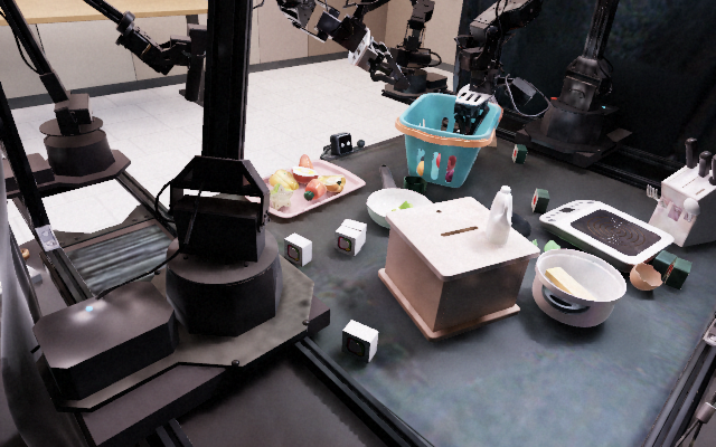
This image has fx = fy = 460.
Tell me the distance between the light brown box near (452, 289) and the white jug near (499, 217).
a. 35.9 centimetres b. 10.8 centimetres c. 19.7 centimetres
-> b
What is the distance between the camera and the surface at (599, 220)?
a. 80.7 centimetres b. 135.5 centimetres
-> a
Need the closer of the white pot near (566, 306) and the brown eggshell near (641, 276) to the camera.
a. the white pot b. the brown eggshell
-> a
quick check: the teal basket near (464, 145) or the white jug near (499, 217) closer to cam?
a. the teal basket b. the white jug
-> b
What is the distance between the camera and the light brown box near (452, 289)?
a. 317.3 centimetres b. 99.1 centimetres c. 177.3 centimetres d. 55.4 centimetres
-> d
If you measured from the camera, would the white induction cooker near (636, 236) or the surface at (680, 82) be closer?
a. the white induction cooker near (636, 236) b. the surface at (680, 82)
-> a
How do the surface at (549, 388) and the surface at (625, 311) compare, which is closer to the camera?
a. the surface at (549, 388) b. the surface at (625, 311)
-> a
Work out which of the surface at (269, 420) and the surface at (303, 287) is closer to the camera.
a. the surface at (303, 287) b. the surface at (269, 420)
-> b
